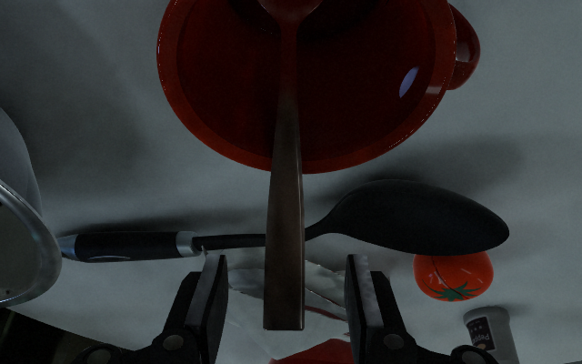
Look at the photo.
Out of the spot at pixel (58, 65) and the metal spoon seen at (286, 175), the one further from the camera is the spot at pixel (58, 65).
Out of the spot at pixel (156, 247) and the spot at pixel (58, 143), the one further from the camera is the spot at pixel (156, 247).
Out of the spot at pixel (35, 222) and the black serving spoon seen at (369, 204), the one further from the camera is the black serving spoon seen at (369, 204).
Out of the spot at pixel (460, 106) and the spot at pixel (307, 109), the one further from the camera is the spot at pixel (460, 106).
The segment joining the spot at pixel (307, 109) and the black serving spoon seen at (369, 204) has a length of 6 inches.
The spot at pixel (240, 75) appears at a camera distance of 7 inches.
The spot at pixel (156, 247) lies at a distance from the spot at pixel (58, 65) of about 6 inches.
